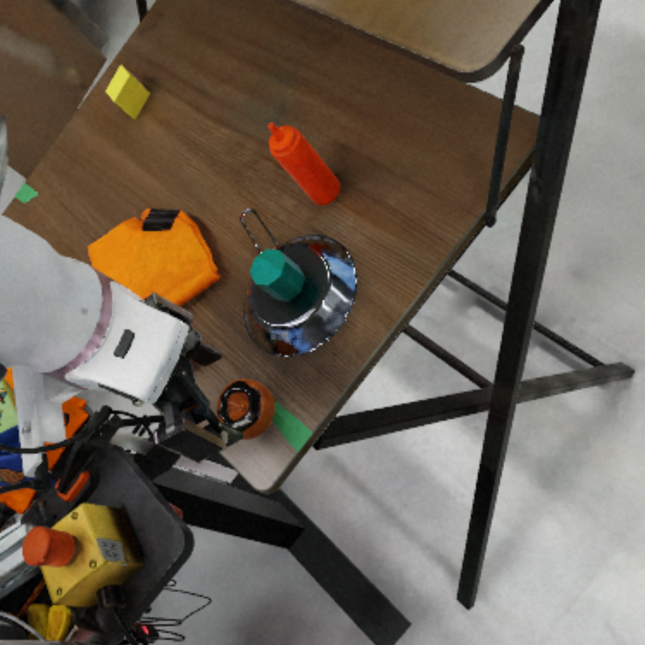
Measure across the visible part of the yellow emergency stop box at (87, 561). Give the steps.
True size ≈ 10.3 cm
Edges: (64, 517), (111, 608)
Size in the image = √((111 − 64)² + (608 − 517)²) = 102 px
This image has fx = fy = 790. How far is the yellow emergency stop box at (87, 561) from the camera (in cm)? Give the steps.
Depth = focal length × true size ÷ size in the image = 790 × 10.3 ÷ 102 = 79.8 cm
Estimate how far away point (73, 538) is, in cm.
77.5
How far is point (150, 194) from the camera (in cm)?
96.9
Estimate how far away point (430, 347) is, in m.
1.116
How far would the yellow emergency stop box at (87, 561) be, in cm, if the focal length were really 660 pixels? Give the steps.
Depth = focal length × true size ÷ size in the image = 660 × 10.3 ÷ 102 = 66.6 cm
